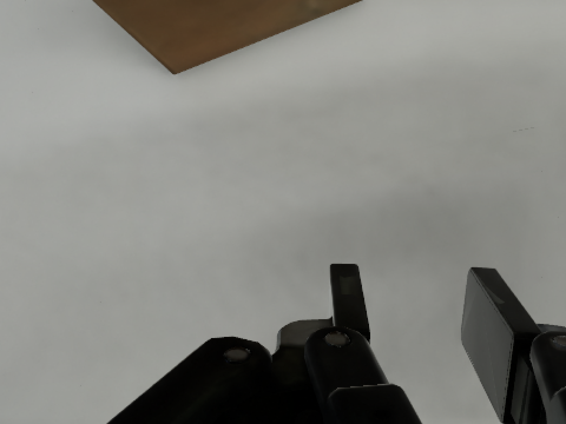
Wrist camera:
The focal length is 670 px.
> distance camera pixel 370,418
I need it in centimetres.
9.5
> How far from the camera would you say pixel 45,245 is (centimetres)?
42.3
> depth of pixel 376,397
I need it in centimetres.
10.0
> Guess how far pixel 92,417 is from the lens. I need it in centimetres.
39.4
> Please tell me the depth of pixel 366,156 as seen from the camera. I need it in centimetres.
38.1
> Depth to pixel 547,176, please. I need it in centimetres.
35.3
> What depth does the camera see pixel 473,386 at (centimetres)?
34.3
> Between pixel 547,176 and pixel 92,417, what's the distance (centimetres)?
29.2
